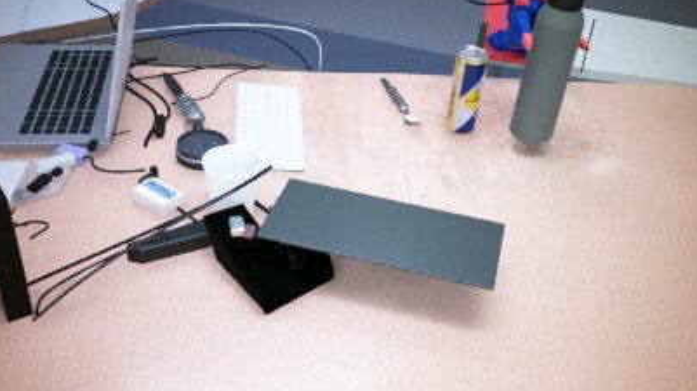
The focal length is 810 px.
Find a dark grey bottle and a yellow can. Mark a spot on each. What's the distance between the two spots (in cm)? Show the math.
Dark grey bottle: at (555, 73), depth ≈ 125.1 cm
Yellow can: at (468, 108), depth ≈ 135.0 cm
Difference in the image plane ≈ 12.5 cm
Depth difference = 135.0 - 125.1 = 9.9 cm
Total distance = sqrt(difference in the image plane^2 + depth difference^2) = sqrt(12.5^2 + 9.9^2) = 15.9 cm
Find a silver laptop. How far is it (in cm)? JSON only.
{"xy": [33, 103], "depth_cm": 133.0}
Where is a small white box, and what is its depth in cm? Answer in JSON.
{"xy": [155, 192], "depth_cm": 115.7}
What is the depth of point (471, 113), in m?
1.360
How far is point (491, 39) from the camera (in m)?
1.639
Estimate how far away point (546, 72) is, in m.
1.251
